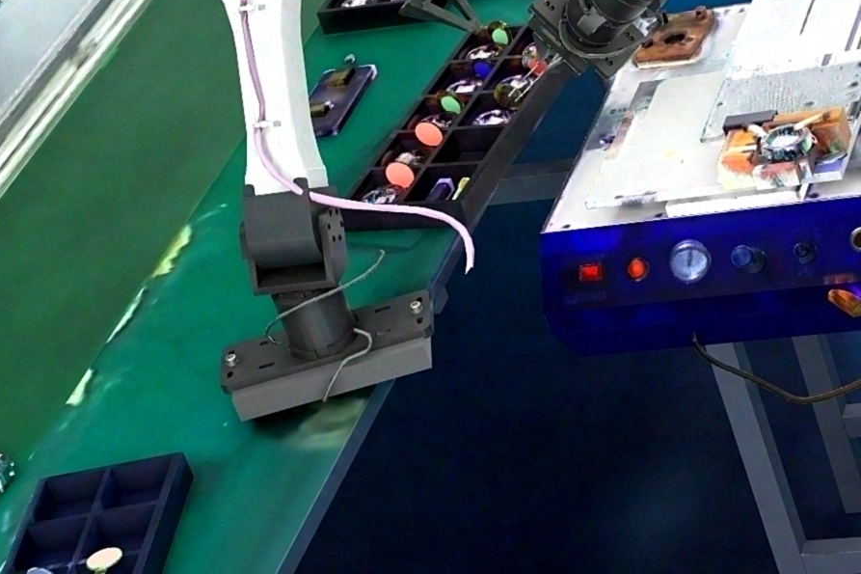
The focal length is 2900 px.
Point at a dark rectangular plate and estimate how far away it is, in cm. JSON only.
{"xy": [336, 99], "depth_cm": 312.0}
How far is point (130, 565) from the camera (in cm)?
246.1
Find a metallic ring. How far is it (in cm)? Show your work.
Position in the image: (783, 140)
Edge pixels: (760, 148), (814, 136)
Size in the image = sqrt((814 - 760)^2 + (148 - 136)^2) = 55 px
Actual size ≈ 5.2 cm
Distance = focal length * actual size / size in the image = 2900 * 5.2 / 55 = 274.2 cm
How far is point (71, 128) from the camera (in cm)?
330.8
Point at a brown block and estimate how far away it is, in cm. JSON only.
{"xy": [686, 30], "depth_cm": 314.3}
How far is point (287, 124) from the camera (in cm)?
256.1
